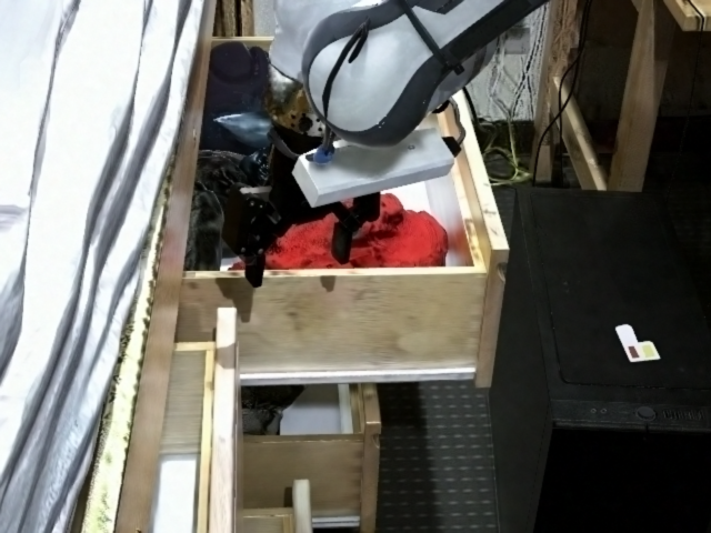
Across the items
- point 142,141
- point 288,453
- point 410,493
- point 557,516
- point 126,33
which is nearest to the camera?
point 126,33

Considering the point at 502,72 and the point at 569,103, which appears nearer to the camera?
the point at 569,103

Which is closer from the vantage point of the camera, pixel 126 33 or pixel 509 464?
pixel 126 33

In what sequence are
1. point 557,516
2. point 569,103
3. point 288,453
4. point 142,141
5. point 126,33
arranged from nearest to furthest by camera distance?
point 126,33 → point 142,141 → point 288,453 → point 557,516 → point 569,103

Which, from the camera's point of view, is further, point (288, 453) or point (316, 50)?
point (288, 453)

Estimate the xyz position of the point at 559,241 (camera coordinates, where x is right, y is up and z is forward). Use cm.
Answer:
(30.7, 3.8, 169.7)

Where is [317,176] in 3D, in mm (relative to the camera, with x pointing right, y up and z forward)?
(-30, 70, 874)

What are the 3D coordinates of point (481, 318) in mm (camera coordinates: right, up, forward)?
(142, -58, 1268)

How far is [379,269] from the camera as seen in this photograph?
48.48 inches

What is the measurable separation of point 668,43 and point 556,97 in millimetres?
670

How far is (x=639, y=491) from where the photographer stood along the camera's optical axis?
1.456 m

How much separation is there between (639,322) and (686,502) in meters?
0.247

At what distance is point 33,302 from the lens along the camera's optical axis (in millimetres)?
538

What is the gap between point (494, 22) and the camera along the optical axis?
718 mm

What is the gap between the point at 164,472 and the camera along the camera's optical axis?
1186 mm

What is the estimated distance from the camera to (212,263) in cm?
135.6

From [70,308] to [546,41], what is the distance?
2.107 metres

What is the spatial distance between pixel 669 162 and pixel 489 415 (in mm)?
1041

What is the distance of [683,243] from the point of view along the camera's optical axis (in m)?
2.501

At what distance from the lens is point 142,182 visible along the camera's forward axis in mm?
811

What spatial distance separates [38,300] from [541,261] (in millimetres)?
1195

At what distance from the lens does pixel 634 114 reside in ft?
6.211

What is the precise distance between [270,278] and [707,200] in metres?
1.703
